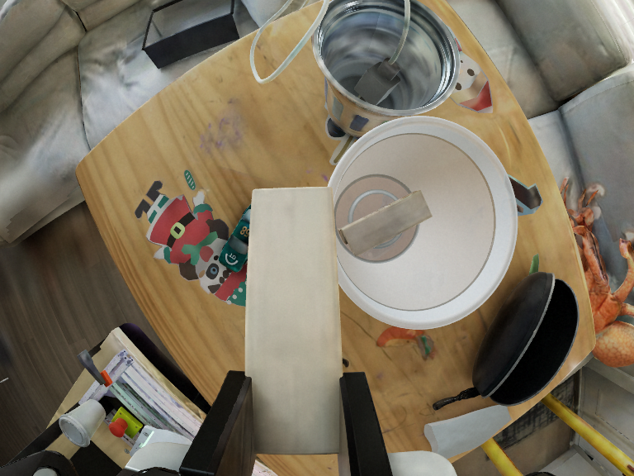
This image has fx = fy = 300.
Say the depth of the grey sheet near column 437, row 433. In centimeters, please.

29.1 cm.

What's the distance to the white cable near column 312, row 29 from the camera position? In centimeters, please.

15.0 cm.

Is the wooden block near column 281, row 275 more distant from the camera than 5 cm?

Yep.

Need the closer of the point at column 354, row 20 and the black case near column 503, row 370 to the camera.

The point at column 354, row 20.

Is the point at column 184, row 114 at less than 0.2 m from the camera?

Nope.

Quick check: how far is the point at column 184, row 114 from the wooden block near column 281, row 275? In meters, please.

0.272 m.

